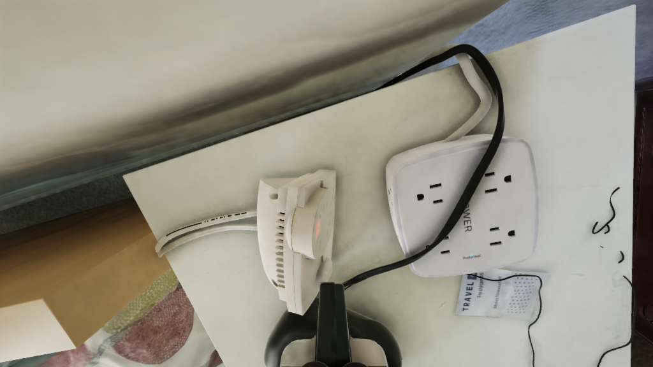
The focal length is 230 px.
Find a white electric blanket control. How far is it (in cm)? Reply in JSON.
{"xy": [296, 220], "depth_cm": 15.5}
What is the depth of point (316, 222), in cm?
15.8
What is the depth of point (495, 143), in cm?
15.7
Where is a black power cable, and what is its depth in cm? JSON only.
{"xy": [481, 167], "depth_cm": 16.0}
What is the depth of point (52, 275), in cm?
22.9
